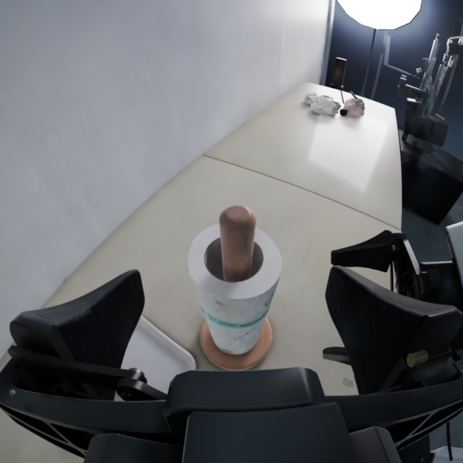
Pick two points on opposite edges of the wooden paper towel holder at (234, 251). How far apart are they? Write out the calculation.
True size ~ 2.4 cm
Opposite edges: (221, 243), (253, 243)
Size in pixels = 253 - 221 = 32 px
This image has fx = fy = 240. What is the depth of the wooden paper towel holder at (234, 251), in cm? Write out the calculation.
Distance = focal length * true size / size in pixels = 240 * 2.4 / 32 = 18.0 cm
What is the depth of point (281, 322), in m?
0.424
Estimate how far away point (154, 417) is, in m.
0.029
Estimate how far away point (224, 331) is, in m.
0.255
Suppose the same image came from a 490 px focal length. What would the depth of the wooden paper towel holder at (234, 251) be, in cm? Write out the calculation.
Distance = focal length * true size / size in pixels = 490 * 2.4 / 32 = 36.8 cm
